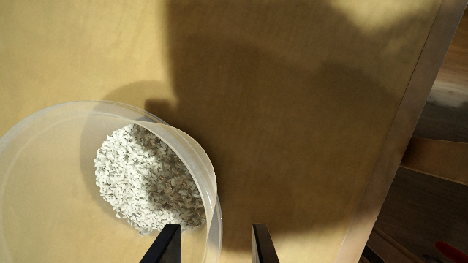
### In the image from the wrist camera, what shift lines the gripper up on the white flakes @ (107,165)? Use a full sentence.
The in-plane displacement between the gripper axis and the white flakes @ (107,165) amounts to 10.5 cm left and 2.0 cm up.

### In the image from the wrist camera, what shift lines the gripper up on the surface at (281,141)? Use a full sentence.
The in-plane displacement between the gripper axis and the surface at (281,141) amounts to 5.2 cm right and 4.2 cm up.

### In the image from the wrist camera, what shift lines the gripper up on the surface at (278,23)? Use a full sentence.
The in-plane displacement between the gripper axis and the surface at (278,23) amounts to 4.8 cm right and 14.6 cm up.

### fingertips—the surface at (344,242) distance? Use a full sentence.
The Euclidean distance from the gripper fingertips to the surface at (344,242) is 14.1 cm.

### Tell me the along-axis distance from the gripper's tips to the white flakes @ (107,165). Use a full sentence.
Projected onto the approach axis, the distance from the fingertips to the white flakes @ (107,165) comes to 7.3 cm.

### Project the fingertip-to-surface at (278,23) vector onto the approach axis: how long is it? Use a full sentence.
In the pointing direction, the distance still to close between the jaws and the surface at (278,23) is 7.7 cm.

### how far do I still have to push forward to be even with the surface at (281,141)
Use a full sentence.
Along where the gripper points, the separation between its tips and the surface at (281,141) is 7.8 cm.

